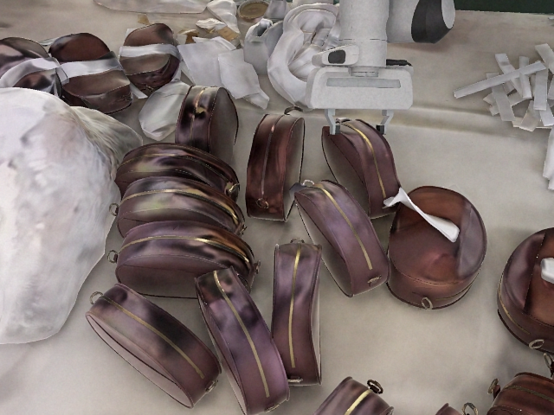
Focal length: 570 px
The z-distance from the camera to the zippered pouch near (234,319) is 0.807 m.
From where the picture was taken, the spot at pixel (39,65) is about 1.211 m away.
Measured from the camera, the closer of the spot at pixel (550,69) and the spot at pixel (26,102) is the spot at pixel (26,102).
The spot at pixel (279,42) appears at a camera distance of 1.411 m.
